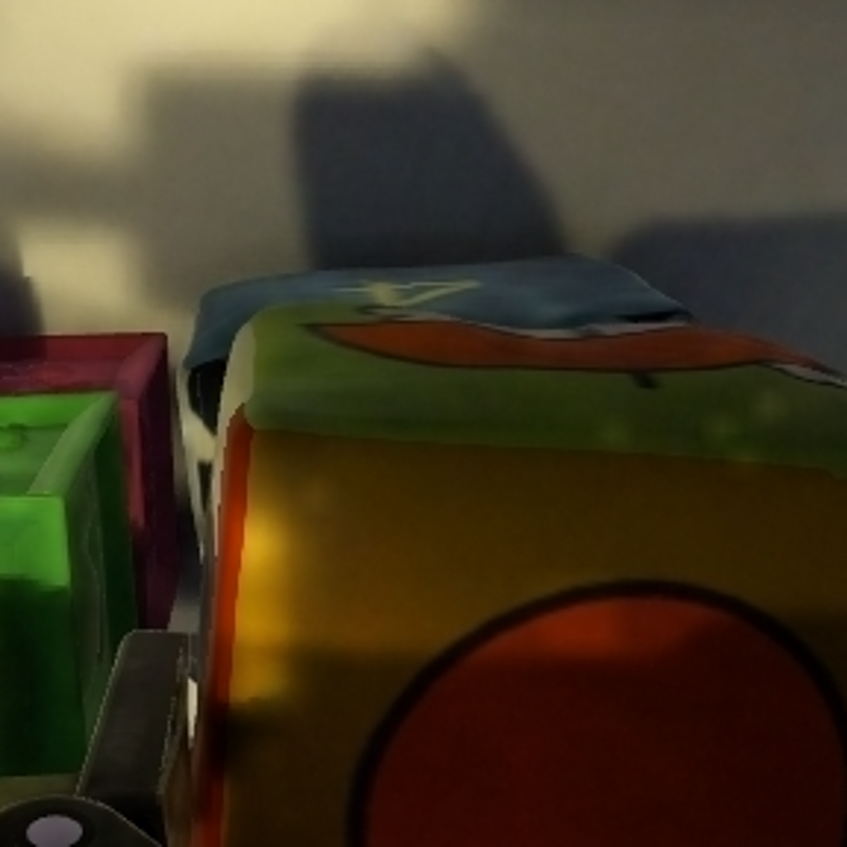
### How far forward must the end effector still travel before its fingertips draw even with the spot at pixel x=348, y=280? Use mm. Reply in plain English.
Along the tool axis, the spot at pixel x=348, y=280 sits beyond the tool tip by 108 mm.

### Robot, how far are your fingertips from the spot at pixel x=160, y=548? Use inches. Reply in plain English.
From the fingertips, the distance to the spot at pixel x=160, y=548 comes to 5.7 in.

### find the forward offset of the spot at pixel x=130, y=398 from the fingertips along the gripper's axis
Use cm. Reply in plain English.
The fingertips would draw even with the spot at pixel x=130, y=398 after a forward move of 8.2 cm.

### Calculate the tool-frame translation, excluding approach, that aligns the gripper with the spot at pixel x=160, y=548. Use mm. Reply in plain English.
To center the spot at pixel x=160, y=548 on the tool axis, the gripper moves 59 mm to the left and 34 mm down.

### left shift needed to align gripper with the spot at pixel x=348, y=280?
yes

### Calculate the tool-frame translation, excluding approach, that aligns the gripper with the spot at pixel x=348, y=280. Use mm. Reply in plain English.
The alignment correction needed for the spot at pixel x=348, y=280 in the tool frame is 23 mm to the left and 25 mm up.

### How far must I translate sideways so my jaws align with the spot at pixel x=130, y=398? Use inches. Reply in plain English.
In the left-right direction, the spot at pixel x=130, y=398 is displaced from the claw by 2.3 in to the left.

